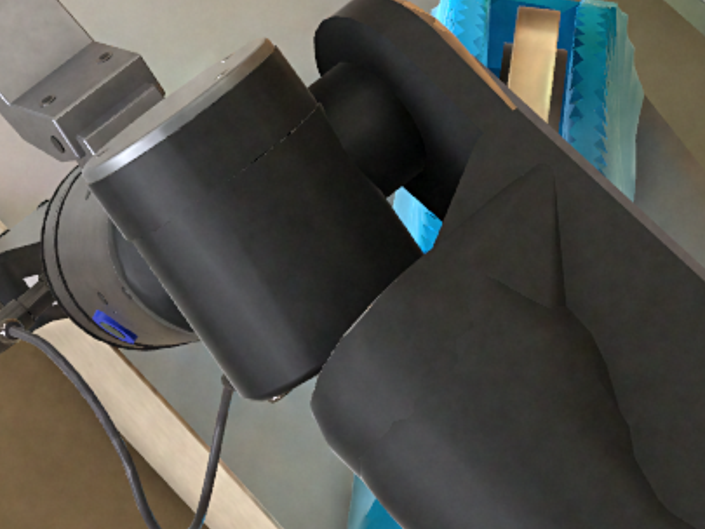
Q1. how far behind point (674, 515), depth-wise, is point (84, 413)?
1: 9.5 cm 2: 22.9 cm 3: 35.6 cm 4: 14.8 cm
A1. 3

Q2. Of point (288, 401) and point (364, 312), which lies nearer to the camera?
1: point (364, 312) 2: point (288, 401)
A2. 1

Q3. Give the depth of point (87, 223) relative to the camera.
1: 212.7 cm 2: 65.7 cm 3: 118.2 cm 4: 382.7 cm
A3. 3

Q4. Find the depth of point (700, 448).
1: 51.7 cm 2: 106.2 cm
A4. 2

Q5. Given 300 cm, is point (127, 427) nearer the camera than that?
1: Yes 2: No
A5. 1

